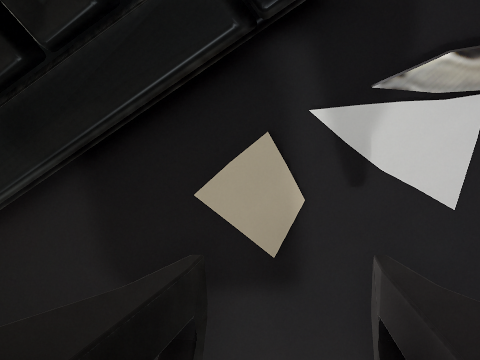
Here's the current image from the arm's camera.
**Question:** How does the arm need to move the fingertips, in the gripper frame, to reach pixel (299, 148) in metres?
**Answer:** Right 0.002 m, up 0.021 m, forward 0.022 m

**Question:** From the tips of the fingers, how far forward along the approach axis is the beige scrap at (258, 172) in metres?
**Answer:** About 0.020 m

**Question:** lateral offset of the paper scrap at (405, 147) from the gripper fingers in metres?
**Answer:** Right 0.025 m

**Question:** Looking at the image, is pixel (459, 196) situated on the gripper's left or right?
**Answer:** Right

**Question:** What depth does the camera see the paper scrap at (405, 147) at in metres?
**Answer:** About 0.160 m

